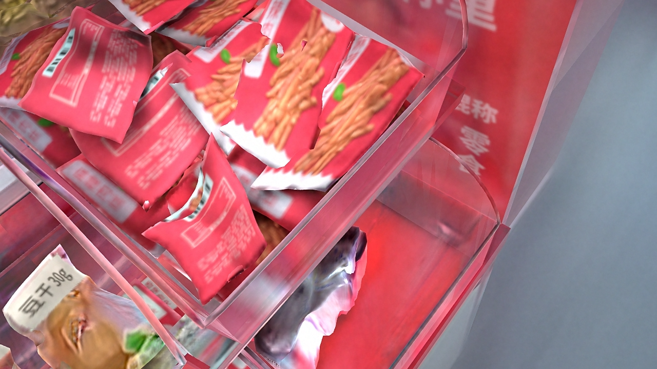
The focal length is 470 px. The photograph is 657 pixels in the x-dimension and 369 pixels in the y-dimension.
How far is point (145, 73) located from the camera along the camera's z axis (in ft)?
1.057

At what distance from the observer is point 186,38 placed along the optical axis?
35.2cm

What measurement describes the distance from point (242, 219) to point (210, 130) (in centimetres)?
7.3

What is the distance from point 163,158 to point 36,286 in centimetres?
10.9

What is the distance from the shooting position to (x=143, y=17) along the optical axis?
0.343 m

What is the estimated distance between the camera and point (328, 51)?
0.357 m

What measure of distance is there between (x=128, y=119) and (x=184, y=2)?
10.8cm

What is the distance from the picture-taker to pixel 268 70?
34.1cm

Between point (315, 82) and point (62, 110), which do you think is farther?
point (315, 82)

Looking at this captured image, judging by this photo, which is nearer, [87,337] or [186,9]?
[87,337]

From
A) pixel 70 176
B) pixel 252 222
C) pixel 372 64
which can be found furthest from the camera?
pixel 372 64

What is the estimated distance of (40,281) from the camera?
0.287m

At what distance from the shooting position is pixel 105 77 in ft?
1.013

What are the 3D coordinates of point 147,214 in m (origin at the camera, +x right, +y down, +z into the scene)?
(-0.119, 0.020, 0.307)

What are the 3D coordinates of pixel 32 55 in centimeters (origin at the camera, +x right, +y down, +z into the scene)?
(-21.5, -9.4, 33.8)

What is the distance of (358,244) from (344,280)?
4.1 centimetres

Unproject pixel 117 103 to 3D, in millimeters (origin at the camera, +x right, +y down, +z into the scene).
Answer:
(-138, -53, 305)

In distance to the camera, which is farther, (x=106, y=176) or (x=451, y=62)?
(x=106, y=176)

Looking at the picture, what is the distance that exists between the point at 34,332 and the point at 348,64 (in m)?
0.274

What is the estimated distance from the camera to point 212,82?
338mm

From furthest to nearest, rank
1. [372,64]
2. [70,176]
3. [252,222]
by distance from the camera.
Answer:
1. [372,64]
2. [70,176]
3. [252,222]

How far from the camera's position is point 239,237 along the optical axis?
28.1 centimetres

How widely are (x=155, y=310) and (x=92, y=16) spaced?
26.0cm
